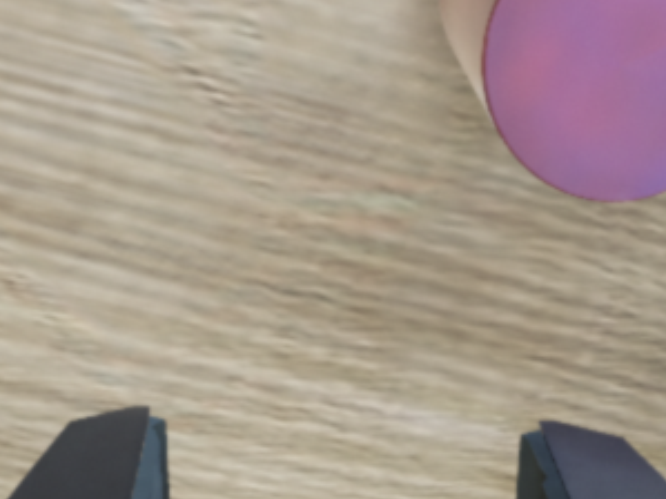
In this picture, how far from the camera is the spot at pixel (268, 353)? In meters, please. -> It's 0.241 meters away.
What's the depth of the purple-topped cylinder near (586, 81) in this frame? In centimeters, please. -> 18.1 centimeters from the camera.
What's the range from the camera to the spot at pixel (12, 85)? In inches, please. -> Roughly 8.5 inches.
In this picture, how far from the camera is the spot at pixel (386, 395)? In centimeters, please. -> 24.7 centimeters or so.
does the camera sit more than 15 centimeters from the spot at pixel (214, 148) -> Yes
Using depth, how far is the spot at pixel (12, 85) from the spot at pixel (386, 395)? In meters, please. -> My estimate is 0.087 meters.
